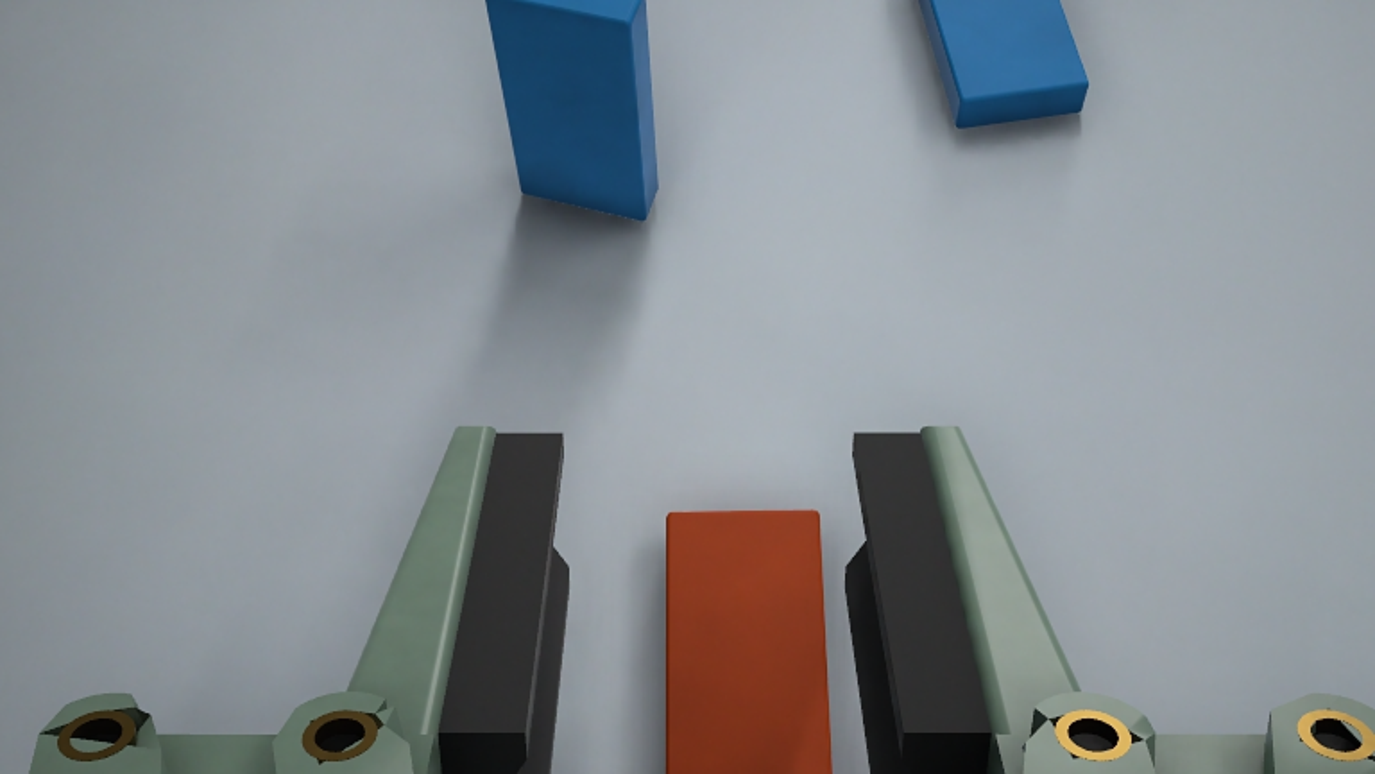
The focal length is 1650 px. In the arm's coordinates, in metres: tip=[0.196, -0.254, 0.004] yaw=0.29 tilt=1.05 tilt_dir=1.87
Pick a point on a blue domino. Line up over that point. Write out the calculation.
Blue domino: pixel (573, 86)
Where the gripper would land: (711, 610)
Error right in the picture ~ -0.018 m
Error up in the picture ~ 0.069 m
Picture right, in the arm's axes = (cos(yaw), sin(yaw)) = (cos(0.29), sin(0.29)) = (0.958, 0.286)
Picture up, in the arm's axes = (-sin(yaw), cos(yaw)) = (-0.286, 0.958)
Move = error right * picture right + error up * picture up = -0.018 * (0.958, 0.286) + 0.069 * (-0.286, 0.958) = (-0.037, 0.061) m
Goal = tip + move = (0.196, -0.254) + (-0.037, 0.061) = (0.159, -0.193) m
Length of the move = sqrt((-0.037)**2 + 0.061**2) = 0.071 m
Lined up before the move (within 0.02 m)? 0.071 >= 0.02, so no
